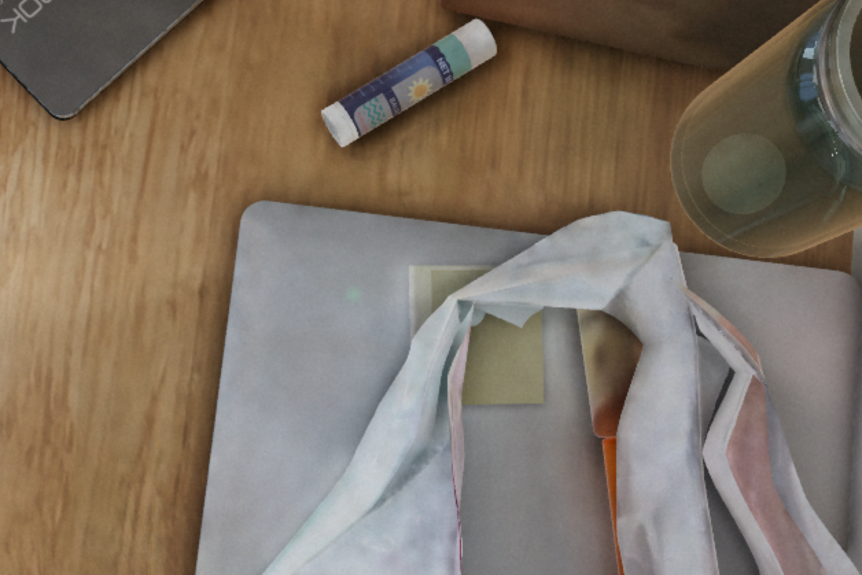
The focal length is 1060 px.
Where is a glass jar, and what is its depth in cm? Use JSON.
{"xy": [816, 190], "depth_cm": 43.4}
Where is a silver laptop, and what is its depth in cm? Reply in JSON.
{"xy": [353, 286], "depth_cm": 51.7}
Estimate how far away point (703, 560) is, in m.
0.452
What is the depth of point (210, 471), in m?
0.504
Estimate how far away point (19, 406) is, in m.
0.516
